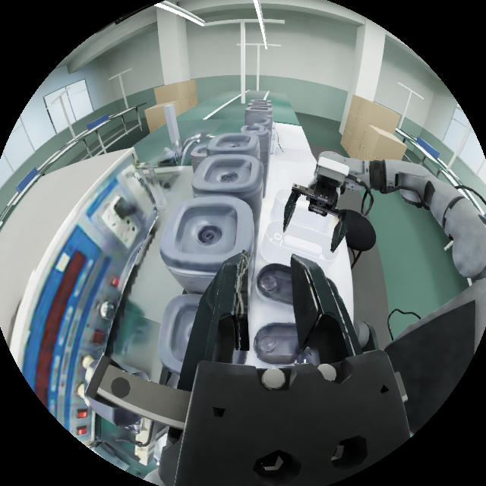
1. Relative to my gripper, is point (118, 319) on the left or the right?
Left
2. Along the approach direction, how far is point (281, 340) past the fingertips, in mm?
Around 84 mm
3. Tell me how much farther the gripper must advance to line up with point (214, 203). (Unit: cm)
Around 6.7 cm
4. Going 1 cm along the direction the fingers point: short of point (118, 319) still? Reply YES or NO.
YES
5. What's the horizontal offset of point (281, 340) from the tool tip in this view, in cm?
Right 5.4 cm
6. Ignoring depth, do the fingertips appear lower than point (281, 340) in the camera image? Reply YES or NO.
NO
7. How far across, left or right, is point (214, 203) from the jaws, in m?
Left 0.046 m
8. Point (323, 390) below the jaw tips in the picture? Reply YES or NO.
YES
